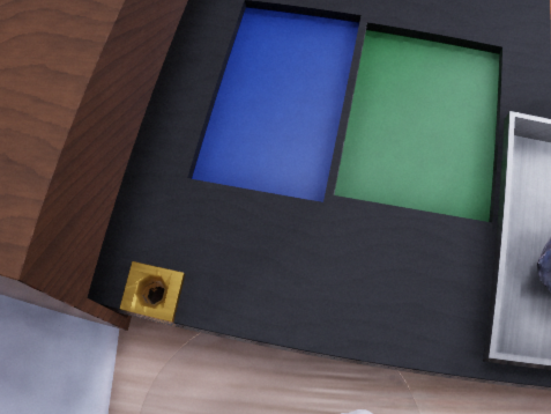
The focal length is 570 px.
### The spot at pixel (x=416, y=222) is how far from the camera?
About 17.8 cm.

### Compare the depth of the case at (x=34, y=64) and the spot at pixel (x=344, y=122); which is closer to the camera?
The case at (x=34, y=64).

### need distance the spot at pixel (x=416, y=222) to the case at (x=34, y=64)
About 12.3 cm.

### How far from the spot at pixel (x=109, y=150) is the spot at pixel (x=453, y=244)?
About 10.8 cm.

### Which of the spot at pixel (x=129, y=134) and the spot at pixel (x=475, y=75) is the camera farther from?
The spot at pixel (x=475, y=75).

